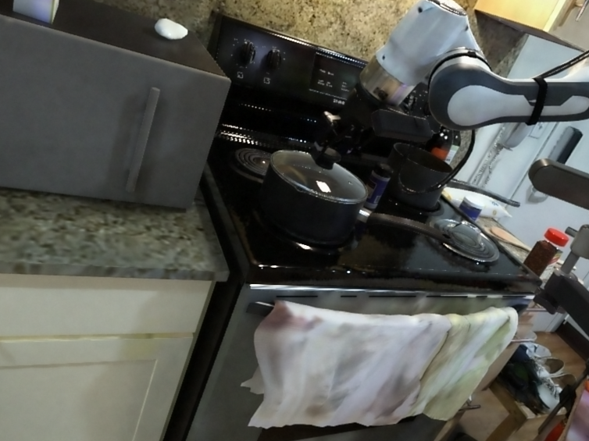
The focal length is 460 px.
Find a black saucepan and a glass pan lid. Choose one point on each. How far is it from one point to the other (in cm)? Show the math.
Black saucepan: at (306, 210), depth ≈ 84.3 cm
Glass pan lid: at (345, 190), depth ≈ 86.7 cm
Difference in the image plane ≈ 8.1 cm
Depth difference = 86.7 − 84.3 = 2.4 cm
Straight-line distance = √(difference in the image plane² + depth difference²) = √(8.1² + 2.4²) = 8.4 cm
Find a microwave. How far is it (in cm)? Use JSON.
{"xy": [95, 138], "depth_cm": 80.2}
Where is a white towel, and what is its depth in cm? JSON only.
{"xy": [292, 373], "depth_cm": 84.1}
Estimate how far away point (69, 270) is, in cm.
70.0
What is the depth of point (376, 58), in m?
0.761
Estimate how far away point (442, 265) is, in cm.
100.6
